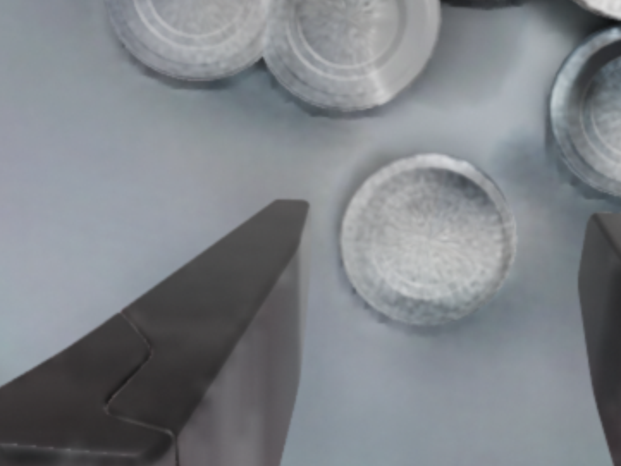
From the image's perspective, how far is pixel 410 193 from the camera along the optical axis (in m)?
0.130

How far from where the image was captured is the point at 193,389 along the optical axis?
0.217ft

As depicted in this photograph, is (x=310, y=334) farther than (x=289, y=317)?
Yes

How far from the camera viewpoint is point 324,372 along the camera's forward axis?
13.9 centimetres

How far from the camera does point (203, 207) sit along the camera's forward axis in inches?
5.37

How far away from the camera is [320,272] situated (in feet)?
0.449

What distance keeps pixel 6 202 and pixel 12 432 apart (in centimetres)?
8.3

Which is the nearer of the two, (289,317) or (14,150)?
(289,317)

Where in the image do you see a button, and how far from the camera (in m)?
[446, 239], 0.132 m

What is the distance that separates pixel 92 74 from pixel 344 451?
0.066 meters

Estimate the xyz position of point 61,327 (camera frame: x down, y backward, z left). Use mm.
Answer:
(14, -141, 36)

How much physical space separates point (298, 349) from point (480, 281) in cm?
4.0

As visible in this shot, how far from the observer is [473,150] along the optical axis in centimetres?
13.2

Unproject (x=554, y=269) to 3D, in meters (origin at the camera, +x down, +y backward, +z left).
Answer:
(0.005, -0.134, -0.035)

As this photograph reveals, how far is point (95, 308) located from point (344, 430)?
41mm

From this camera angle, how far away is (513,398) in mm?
138

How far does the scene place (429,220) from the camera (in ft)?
0.431
